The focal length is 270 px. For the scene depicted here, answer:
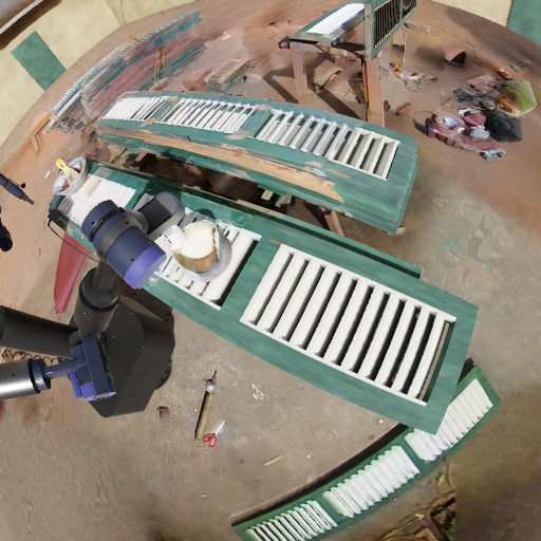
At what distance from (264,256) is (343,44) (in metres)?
1.51

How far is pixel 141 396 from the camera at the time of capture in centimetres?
121.0

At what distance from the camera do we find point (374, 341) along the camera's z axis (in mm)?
554

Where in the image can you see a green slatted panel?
[405, 453]

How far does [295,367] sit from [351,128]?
789 mm

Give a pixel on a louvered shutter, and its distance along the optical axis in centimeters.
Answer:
[130,108], 113.8 centimeters

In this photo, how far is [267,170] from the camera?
877mm

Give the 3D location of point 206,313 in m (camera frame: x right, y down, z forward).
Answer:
(-0.158, 0.106, 0.649)

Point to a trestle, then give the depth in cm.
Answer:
(370,75), 122.0 cm

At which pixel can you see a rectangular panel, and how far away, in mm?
[348, 20], 1280 mm

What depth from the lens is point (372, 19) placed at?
86.0cm

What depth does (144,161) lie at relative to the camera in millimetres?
1914

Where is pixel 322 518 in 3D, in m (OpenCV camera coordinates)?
(0.285, 1.348, 1.006)

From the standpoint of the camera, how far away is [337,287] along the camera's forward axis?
61.6 centimetres

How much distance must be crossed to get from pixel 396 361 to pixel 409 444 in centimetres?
94.0

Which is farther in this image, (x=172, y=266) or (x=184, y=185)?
(x=184, y=185)

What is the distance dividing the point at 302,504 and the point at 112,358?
1245mm

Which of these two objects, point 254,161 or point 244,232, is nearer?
point 244,232

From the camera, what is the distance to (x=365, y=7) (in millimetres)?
798

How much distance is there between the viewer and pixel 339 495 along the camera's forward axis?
1030 mm

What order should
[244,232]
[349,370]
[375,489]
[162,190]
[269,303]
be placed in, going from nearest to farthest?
[349,370]
[269,303]
[244,232]
[162,190]
[375,489]
